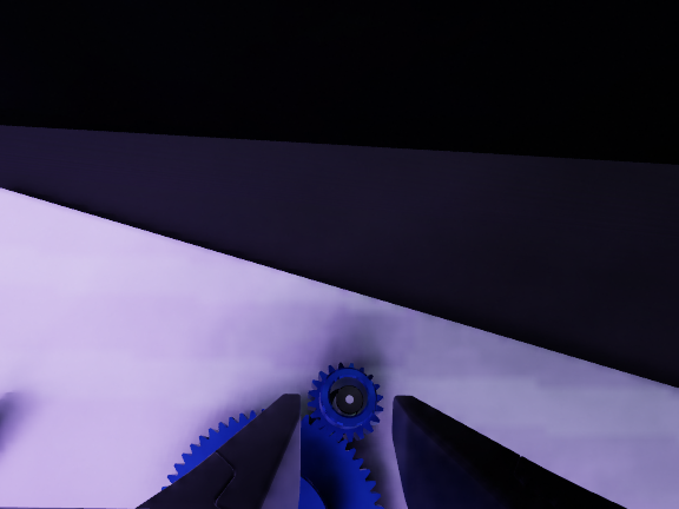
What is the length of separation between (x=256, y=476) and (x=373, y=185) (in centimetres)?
13.9

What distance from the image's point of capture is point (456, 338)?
0.152 metres

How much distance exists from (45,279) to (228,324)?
6.8cm

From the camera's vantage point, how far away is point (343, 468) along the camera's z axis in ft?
0.403

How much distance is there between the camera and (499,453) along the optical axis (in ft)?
0.234

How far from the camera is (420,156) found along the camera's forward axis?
0.191 metres

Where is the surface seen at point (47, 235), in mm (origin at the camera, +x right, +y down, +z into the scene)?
(-109, -7, 156)

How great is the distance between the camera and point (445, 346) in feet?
0.492

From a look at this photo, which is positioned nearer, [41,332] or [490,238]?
[41,332]

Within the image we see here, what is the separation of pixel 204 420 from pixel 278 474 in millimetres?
80

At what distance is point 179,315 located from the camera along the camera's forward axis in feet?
0.483

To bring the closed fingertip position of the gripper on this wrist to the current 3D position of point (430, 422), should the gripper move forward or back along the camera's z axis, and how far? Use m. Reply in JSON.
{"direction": "back", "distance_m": 0.019}

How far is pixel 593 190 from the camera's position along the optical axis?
189 mm

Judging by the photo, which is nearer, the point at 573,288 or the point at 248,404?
the point at 248,404

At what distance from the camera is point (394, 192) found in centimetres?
18.2

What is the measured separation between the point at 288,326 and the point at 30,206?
0.363 feet

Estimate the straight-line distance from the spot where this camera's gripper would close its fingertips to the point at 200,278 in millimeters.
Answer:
77

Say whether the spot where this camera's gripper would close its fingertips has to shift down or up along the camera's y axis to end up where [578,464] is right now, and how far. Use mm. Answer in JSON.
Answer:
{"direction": "down", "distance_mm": 25}

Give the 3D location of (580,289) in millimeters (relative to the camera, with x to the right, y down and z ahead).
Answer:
(87, 13, 170)

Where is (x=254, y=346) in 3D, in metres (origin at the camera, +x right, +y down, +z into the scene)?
(-0.029, 0.031, 0.145)

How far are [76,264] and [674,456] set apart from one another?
0.666 ft

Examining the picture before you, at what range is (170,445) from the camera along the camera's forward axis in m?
0.130

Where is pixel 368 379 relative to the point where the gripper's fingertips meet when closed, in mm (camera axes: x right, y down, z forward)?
(6, -3, 20)

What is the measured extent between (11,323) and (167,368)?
0.057 meters
